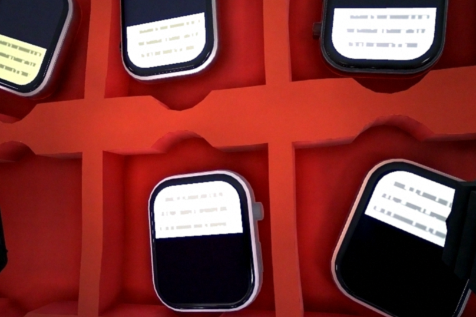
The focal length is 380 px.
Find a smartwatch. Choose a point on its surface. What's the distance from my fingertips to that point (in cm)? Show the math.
Where the fingertips would meet: pixel (229, 224), depth ~ 7.0 cm
Smartwatch: pixel (224, 257), depth ~ 13.6 cm
Forward = object depth - fingertip depth = 13.6 - 7.0 = 6.6 cm
Right of the fingertips ~ -0.1 cm
Down from the fingertips ~ 2.4 cm
Straight-line distance = sqrt(forward**2 + right**2 + down**2) = sqrt(6.6**2 + (-0.1)**2 + 2.4**2) = 7.0 cm
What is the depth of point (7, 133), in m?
0.16
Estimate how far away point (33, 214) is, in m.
0.17
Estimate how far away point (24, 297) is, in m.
0.17
